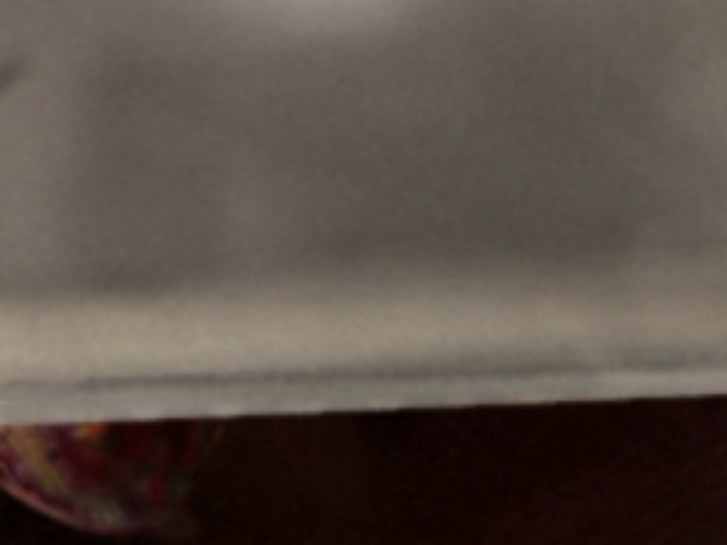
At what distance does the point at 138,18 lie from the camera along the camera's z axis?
162 mm

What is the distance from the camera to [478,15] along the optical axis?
0.520ft

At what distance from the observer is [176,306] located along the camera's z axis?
0.549 ft

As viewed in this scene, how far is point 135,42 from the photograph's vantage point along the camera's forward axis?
0.533 feet

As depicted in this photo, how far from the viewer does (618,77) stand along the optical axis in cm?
15.8

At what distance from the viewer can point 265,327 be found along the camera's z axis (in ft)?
0.545

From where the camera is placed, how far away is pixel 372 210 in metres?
0.164
